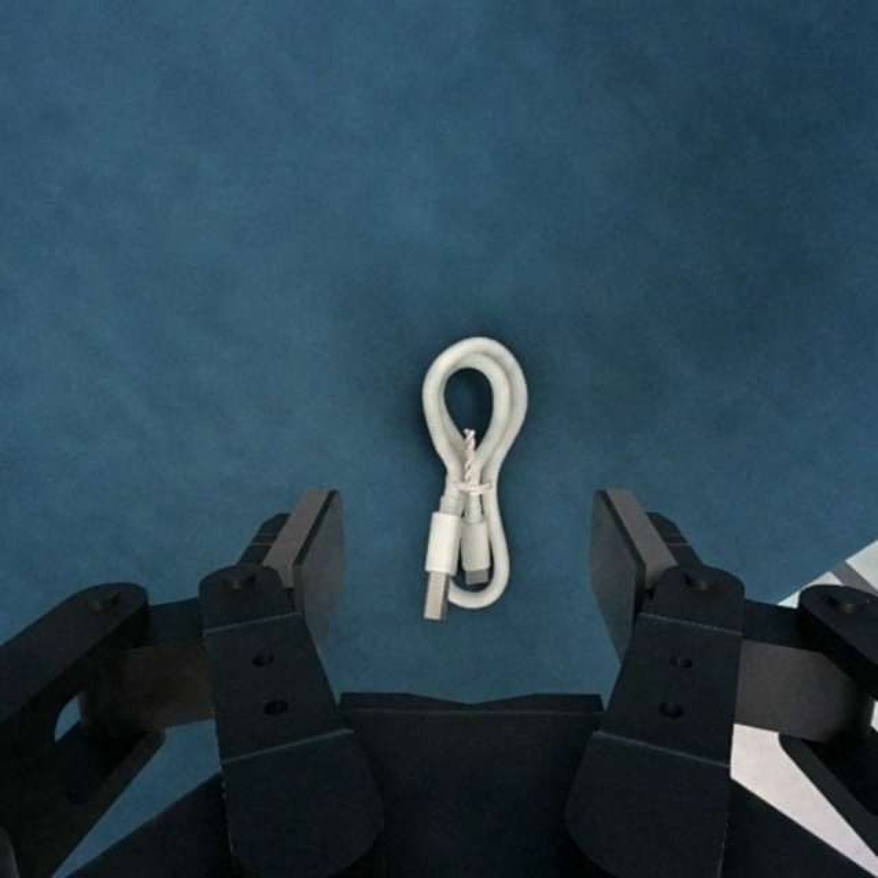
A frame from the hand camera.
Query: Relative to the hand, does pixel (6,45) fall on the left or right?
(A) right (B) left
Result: (B)
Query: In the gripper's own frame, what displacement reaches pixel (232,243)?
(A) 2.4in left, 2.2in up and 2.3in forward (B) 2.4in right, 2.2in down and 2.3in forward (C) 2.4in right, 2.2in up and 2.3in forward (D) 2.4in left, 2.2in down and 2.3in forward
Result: (A)
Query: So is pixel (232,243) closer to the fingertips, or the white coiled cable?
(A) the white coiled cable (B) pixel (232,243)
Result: (A)
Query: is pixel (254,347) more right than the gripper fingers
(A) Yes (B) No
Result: (B)
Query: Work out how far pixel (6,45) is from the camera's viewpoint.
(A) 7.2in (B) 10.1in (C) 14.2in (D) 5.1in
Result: (A)
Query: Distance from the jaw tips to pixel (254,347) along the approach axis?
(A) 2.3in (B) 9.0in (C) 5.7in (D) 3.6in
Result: (A)
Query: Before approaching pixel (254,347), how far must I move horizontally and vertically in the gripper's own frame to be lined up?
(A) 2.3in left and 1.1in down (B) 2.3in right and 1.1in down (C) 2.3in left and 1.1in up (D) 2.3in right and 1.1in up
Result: (C)
